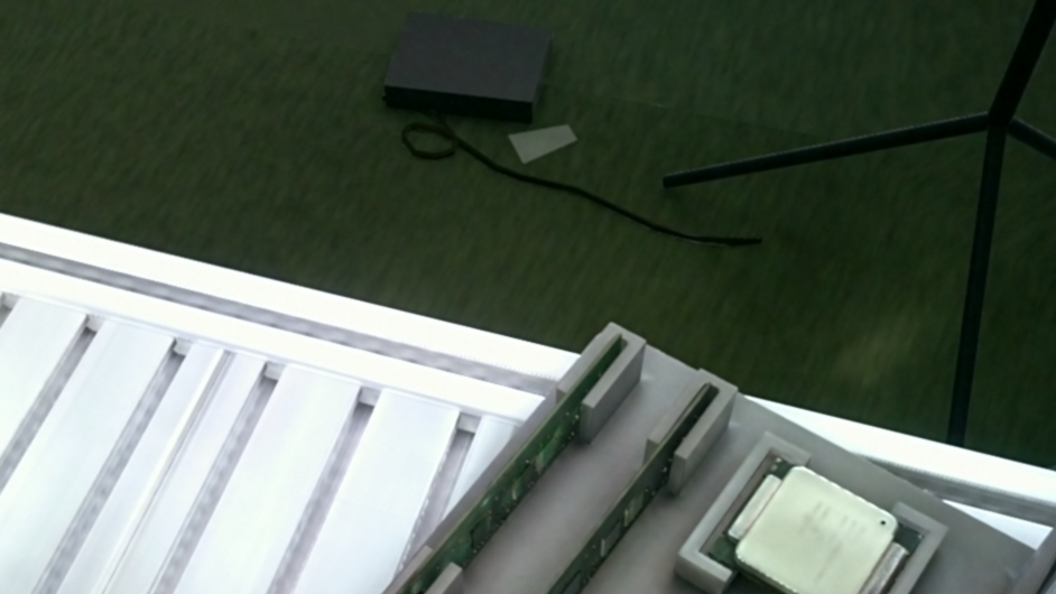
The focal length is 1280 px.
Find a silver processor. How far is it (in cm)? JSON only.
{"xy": [799, 535], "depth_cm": 41.4}
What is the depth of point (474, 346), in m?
0.495
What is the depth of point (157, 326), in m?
0.515
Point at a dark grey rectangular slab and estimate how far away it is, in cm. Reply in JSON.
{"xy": [456, 61], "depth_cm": 173.9}
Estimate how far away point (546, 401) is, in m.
0.471
